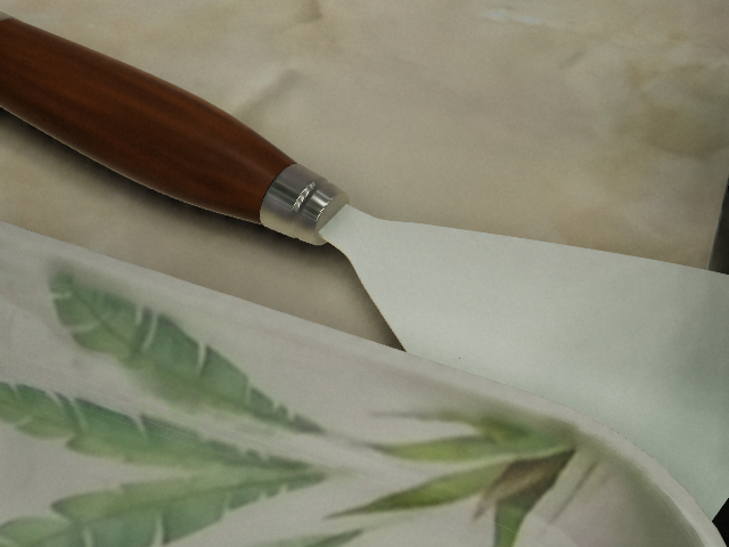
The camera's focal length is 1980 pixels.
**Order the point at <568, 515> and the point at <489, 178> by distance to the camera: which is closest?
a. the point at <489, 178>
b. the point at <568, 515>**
b. the point at <568, 515>

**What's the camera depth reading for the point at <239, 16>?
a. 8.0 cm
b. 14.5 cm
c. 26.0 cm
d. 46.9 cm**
d. 46.9 cm

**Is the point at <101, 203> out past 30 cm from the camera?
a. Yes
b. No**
a. Yes

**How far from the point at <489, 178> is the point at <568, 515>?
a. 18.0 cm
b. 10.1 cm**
b. 10.1 cm

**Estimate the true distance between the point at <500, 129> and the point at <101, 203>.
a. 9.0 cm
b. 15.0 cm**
a. 9.0 cm

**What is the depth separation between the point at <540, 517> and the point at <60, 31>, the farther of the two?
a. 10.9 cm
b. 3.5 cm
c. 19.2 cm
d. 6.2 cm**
a. 10.9 cm

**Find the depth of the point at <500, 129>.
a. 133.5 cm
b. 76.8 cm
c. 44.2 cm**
c. 44.2 cm

